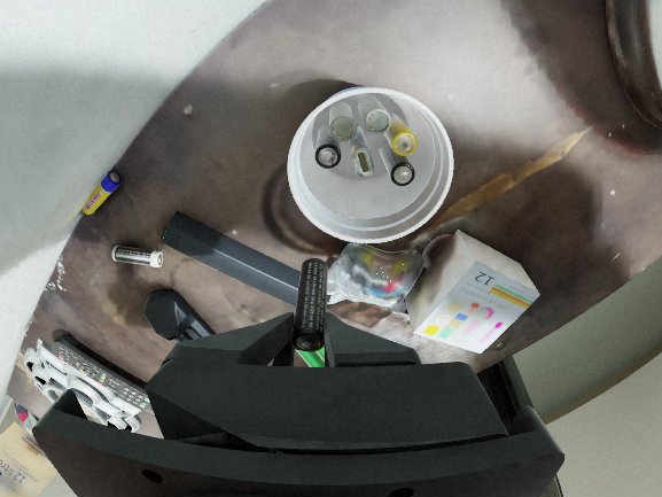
Q1. So how far away from us is the black battery cover @ [271, 273] in this picture, in centimeters?
A1. The black battery cover @ [271, 273] sits about 27.0 cm away.

Q2. If I'm looking through this camera, how far away is pixel [316, 64], in centimeters?
A2. About 19.0 cm from the camera.

Q3. How far into the scene is pixel [244, 43], counting from the camera, in centimeters?
A3. Pixel [244, 43] sits about 18.0 cm away.

Q4. Depth ordering question: pixel [370, 40] in front of the white printed box @ [462, 310] relative to the camera? (Y/N)
A4. Y

Q5. Could you figure out which of pixel [33, 116] and pixel [581, 183] is farther away?
A5. I'd go with pixel [581, 183].

Q6. please estimate depth for pixel [481, 307]
Measure in centimeters.
A6. 24.7 cm, roughly.

